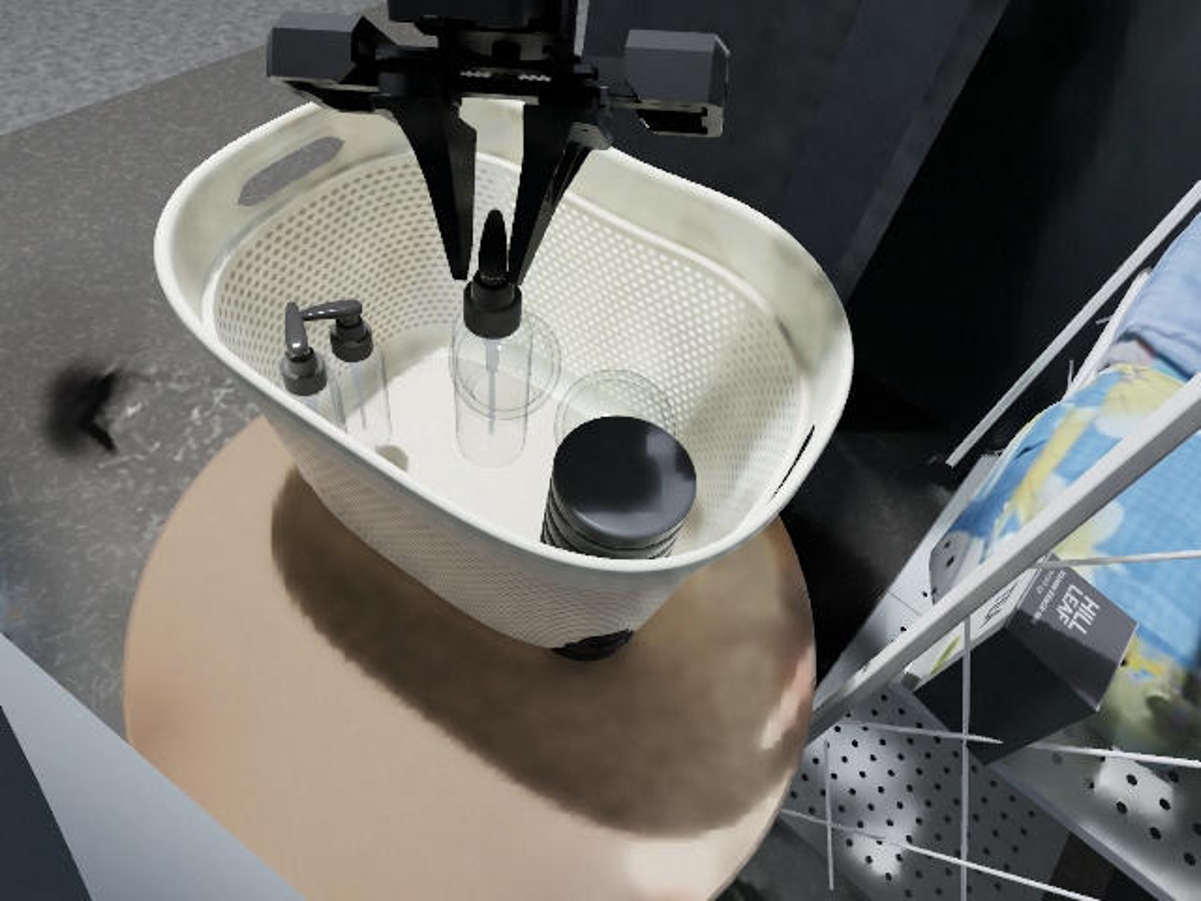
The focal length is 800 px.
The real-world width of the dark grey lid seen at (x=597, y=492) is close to 3.0 in.
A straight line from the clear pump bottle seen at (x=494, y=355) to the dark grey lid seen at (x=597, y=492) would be 3.5 in long.
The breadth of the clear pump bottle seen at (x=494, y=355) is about 1.5 in.
